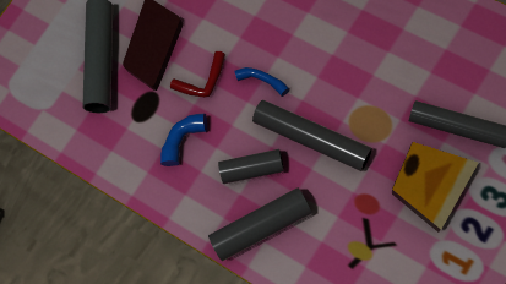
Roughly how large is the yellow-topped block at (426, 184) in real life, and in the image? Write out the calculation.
Real size ≈ 6.7 cm
Edges: (412, 211), (445, 151)
Size in pixels = √((445 − 412)² + (211 − 151)²) = 68 px
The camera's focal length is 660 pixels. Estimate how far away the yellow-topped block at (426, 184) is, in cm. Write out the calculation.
Distance from the camera = focal length × real size ÷ size in pixels = 660 × 6.7 ÷ 68 = 65.0 cm
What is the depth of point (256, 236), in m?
0.65
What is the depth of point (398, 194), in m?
0.64
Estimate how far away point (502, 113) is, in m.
0.66
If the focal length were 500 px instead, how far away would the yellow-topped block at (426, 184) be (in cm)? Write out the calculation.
Distance from the camera = focal length × real size ÷ size in pixels = 500 × 6.7 ÷ 68 = 49.3 cm
